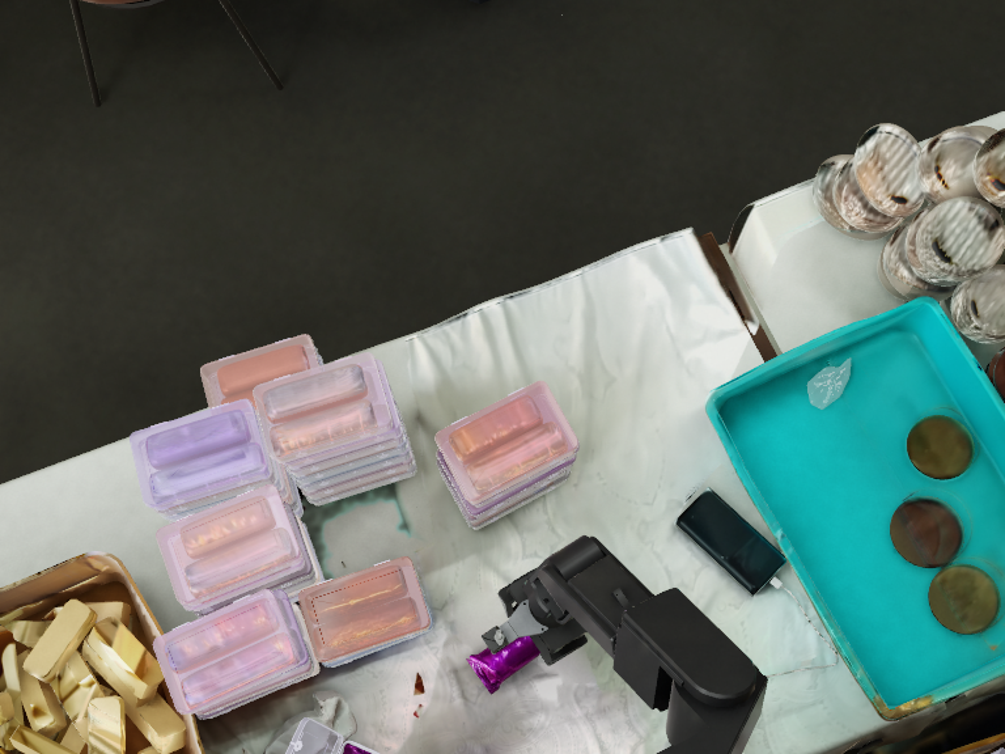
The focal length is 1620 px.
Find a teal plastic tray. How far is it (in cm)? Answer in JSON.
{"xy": [828, 533], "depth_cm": 219.6}
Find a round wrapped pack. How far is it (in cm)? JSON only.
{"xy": [949, 240], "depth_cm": 211.2}
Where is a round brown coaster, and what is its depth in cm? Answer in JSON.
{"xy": [965, 606], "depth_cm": 215.0}
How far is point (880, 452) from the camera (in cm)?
223.2
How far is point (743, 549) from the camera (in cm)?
217.6
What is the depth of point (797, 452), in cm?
223.5
